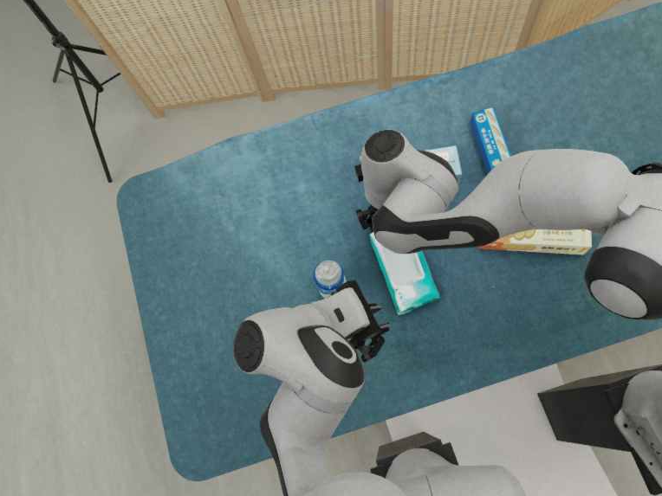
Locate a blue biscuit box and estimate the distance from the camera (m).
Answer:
(488, 148), 1.254 m

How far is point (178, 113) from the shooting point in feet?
7.47

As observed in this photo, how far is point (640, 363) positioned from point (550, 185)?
4.707 feet

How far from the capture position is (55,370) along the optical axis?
6.612ft

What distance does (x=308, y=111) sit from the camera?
2.22m

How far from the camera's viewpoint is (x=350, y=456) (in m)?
1.83

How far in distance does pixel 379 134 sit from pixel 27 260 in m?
1.76

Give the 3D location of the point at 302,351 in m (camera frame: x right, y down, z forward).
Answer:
(-0.037, 0.135, 0.726)

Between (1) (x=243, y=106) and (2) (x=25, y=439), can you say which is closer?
(2) (x=25, y=439)

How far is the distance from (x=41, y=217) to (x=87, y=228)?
0.21m

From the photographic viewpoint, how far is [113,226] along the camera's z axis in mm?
2160

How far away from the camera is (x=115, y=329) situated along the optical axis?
2.04m

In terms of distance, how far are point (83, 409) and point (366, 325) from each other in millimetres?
1548

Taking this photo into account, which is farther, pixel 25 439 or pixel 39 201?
pixel 39 201

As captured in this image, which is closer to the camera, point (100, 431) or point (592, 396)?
point (592, 396)

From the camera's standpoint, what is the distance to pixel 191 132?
2246 millimetres

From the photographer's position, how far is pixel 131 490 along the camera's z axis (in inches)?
73.66

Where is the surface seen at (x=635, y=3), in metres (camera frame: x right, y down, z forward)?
(1.223, -0.985, 2.223)
